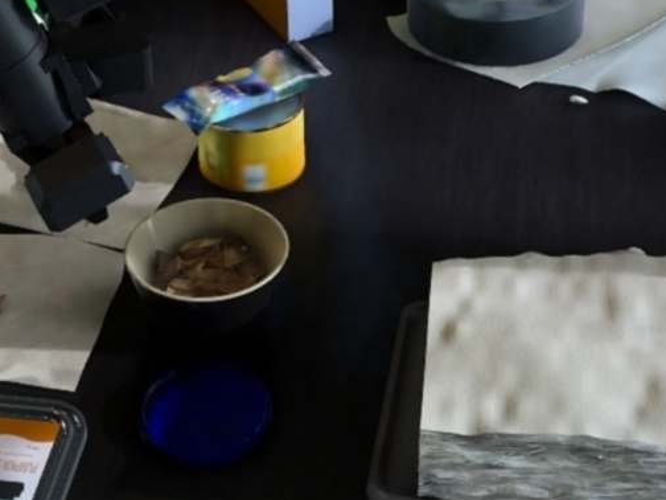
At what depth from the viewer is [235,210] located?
49.94 inches

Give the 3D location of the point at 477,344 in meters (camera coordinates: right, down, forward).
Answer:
(0.089, 0.058, 1.114)

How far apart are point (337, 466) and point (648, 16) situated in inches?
23.79

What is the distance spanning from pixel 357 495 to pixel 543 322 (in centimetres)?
15.9

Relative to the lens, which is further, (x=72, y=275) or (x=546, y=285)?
(x=72, y=275)

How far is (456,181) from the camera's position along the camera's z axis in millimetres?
1393

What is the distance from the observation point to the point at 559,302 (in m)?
1.146

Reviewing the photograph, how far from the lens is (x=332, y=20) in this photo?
1.568 meters

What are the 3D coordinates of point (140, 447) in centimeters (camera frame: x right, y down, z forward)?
(-12.5, 12.9, 116.6)

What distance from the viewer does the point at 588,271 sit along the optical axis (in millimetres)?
1165

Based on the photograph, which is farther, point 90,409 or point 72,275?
point 72,275

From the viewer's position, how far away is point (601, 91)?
4.886 feet

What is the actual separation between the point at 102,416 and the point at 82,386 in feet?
0.109

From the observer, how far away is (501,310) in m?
1.139

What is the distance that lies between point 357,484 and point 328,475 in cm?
2.0

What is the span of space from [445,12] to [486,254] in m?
0.276

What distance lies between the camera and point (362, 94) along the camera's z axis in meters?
1.493

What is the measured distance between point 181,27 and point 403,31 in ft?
0.648

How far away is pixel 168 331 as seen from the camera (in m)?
1.227

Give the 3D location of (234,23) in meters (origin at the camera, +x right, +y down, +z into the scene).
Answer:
(-0.088, -0.202, 1.589)
